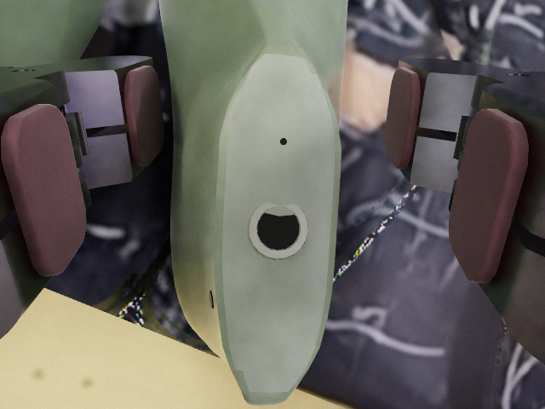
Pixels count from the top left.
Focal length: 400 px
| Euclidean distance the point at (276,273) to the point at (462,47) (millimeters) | 180 |
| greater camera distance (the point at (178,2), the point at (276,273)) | point at (178,2) |
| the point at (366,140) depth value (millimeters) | 197 |
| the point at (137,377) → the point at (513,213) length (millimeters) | 183 |
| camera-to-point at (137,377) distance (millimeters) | 191 |
